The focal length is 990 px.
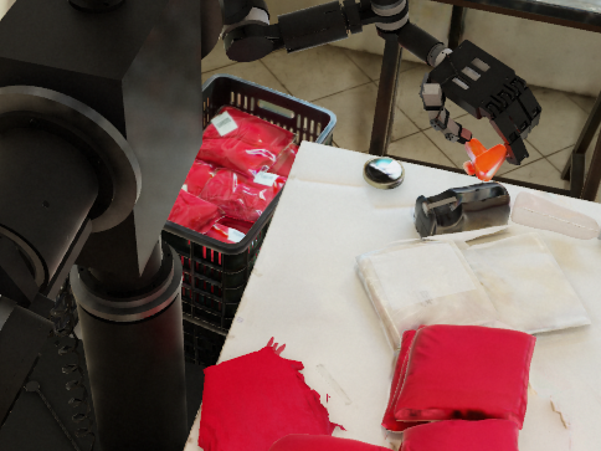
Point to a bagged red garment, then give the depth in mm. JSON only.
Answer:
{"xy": [245, 137], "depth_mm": 2583}

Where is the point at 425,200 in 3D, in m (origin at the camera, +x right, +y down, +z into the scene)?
(0.249, -0.050, 1.955)

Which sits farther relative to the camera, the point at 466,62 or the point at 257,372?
the point at 466,62

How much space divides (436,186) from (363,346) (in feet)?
1.509

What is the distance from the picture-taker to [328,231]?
1968mm

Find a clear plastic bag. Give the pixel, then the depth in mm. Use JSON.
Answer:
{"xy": [446, 272], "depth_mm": 1831}

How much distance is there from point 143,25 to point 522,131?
2.844 ft

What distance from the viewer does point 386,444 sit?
1.636 meters

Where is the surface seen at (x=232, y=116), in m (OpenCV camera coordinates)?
(-0.179, -0.290, 2.628)

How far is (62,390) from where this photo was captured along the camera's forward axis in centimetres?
214.5

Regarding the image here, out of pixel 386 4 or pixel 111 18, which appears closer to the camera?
pixel 111 18

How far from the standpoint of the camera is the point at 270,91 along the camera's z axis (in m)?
2.594

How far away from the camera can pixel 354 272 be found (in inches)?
74.65

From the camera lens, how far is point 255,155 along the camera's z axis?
2.553m

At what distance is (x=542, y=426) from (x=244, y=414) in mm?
511

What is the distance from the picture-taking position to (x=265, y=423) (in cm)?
162.2

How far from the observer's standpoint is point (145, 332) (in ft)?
5.223

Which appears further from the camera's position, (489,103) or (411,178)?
(411,178)

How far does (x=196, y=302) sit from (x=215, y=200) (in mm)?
260
